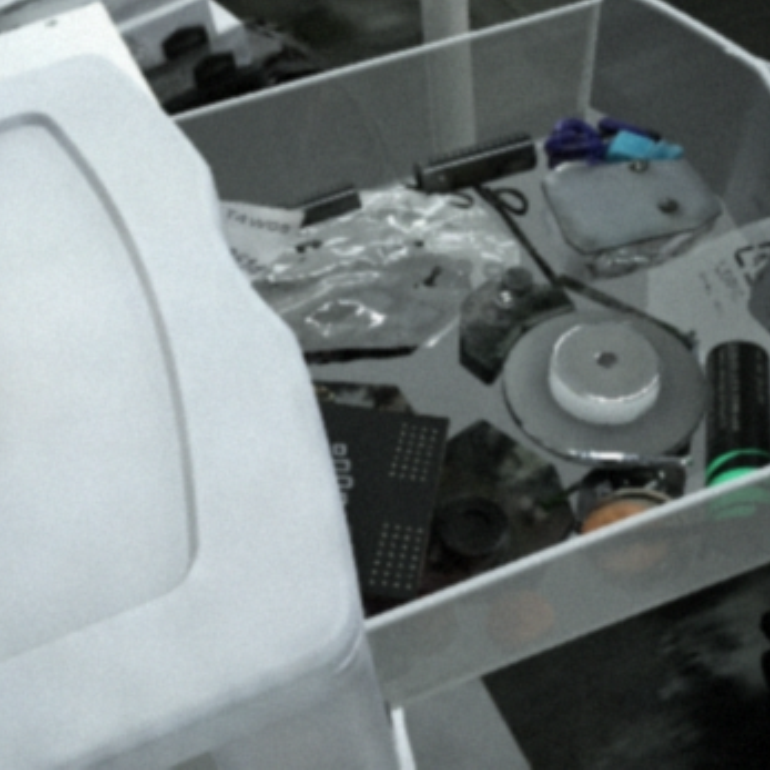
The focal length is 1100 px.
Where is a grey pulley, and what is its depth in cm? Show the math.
Location: (600, 402)
Edge pixels: (502, 389), (705, 380)
Apparent span = sqrt((705 - 502)^2 + (389 - 380)^2) = 203 px
Actual span: about 4.6 cm
Distance = focal length * actual span / apparent span = 1100 * 4.6 / 203 = 24.9 cm
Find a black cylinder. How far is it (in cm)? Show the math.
Location: (444, 176)
Edge pixels: (415, 182), (534, 149)
Apparent span = sqrt((534 - 415)^2 + (182 - 149)^2) = 123 px
Actual span: about 3.4 cm
Distance = focal length * actual span / apparent span = 1100 * 3.4 / 123 = 30.4 cm
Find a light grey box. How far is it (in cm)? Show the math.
Location: (629, 236)
Edge pixels: (546, 229), (711, 193)
Apparent span = sqrt((711 - 546)^2 + (229 - 193)^2) = 169 px
Actual span: about 4.3 cm
Distance = focal length * actual span / apparent span = 1100 * 4.3 / 169 = 28.0 cm
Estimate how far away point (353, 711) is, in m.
0.16
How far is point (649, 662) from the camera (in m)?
1.21
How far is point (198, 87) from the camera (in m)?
1.18
